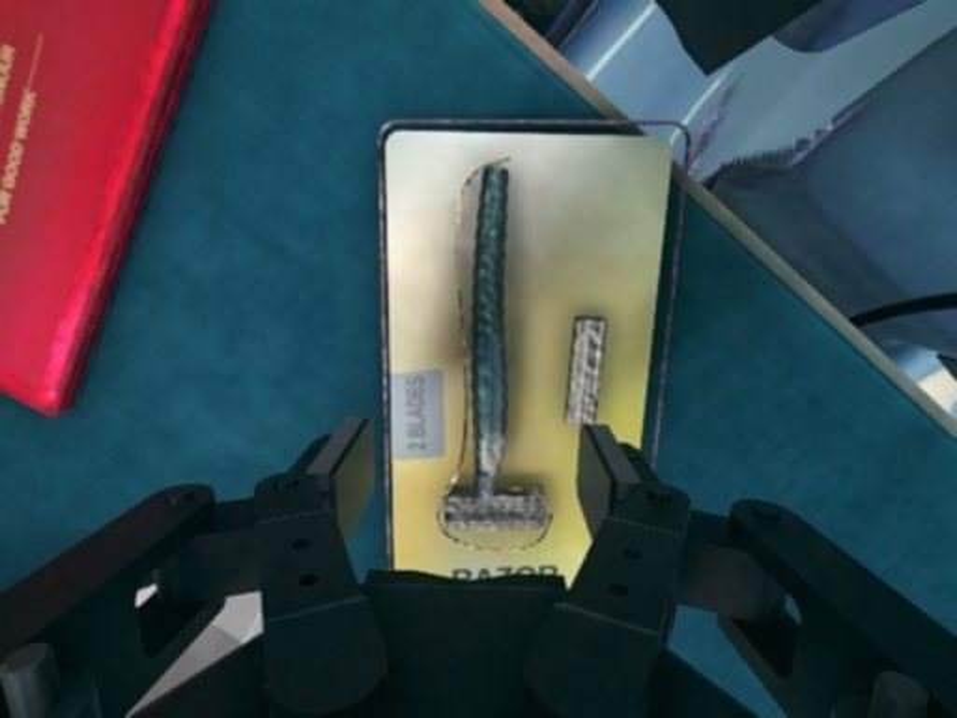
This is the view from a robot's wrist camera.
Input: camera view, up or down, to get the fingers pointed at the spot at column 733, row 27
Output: up
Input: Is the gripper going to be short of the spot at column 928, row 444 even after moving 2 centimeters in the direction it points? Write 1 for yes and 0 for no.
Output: 1
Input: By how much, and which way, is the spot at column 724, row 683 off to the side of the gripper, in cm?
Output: 10.4 centimeters right
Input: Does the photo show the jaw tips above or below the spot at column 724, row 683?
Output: above
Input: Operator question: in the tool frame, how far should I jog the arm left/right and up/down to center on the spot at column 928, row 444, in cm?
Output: 16.7 centimeters right, then 1.8 centimeters down
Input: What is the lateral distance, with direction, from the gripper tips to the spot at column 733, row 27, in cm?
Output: 18.2 centimeters right
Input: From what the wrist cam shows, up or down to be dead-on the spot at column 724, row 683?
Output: down
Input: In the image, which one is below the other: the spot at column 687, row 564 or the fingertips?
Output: the spot at column 687, row 564
